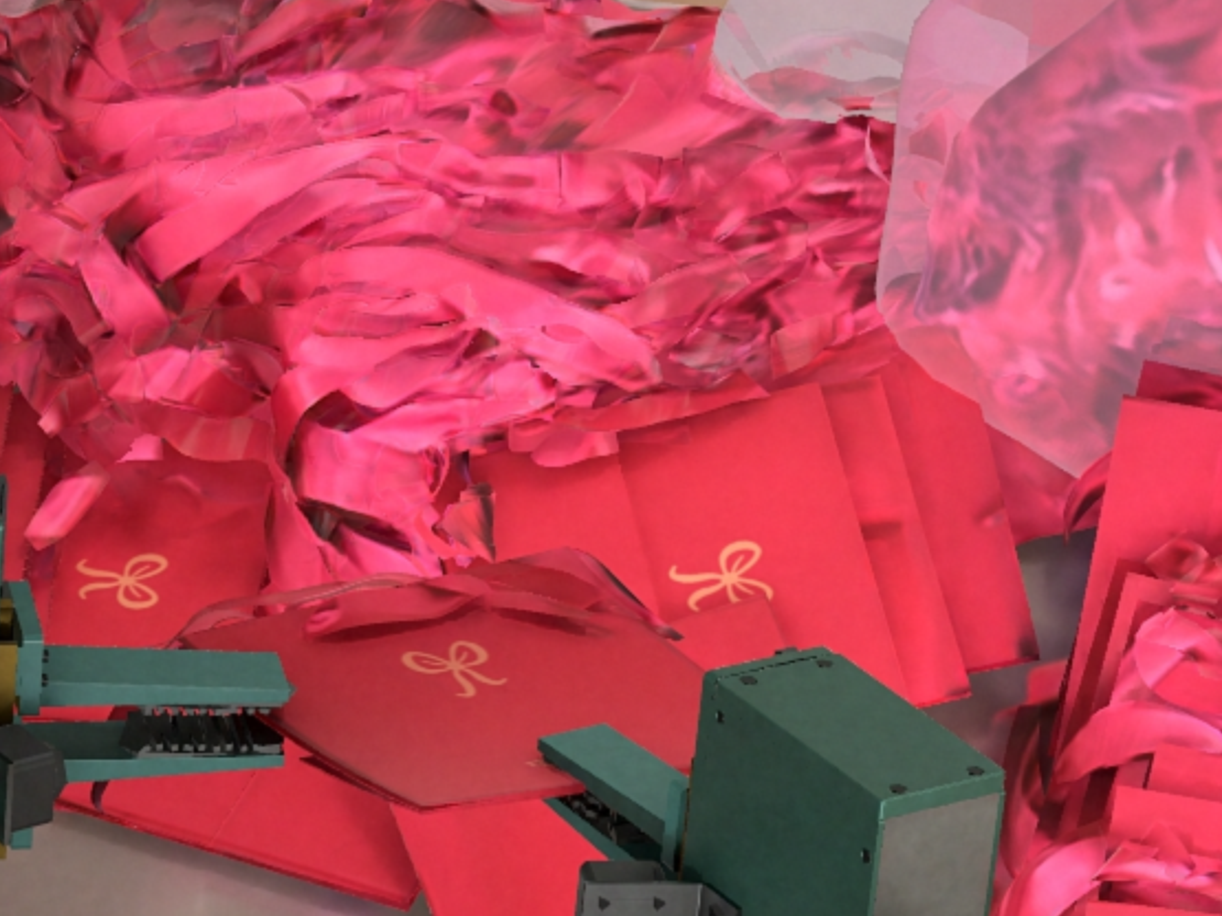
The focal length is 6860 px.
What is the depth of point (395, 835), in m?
2.279
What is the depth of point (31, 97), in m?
2.520
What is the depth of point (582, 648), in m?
2.120
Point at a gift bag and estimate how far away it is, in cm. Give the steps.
Position in the image: (932, 452)
Edge pixels: (918, 513), (999, 484)
Size in pixels = sqrt((999 - 918)^2 + (513 - 484)^2) = 86 px
Physical size ≈ 3.0 cm
Depth = focal length * physical size / size in pixels = 6860 * 3.0 / 86 = 239.3 cm
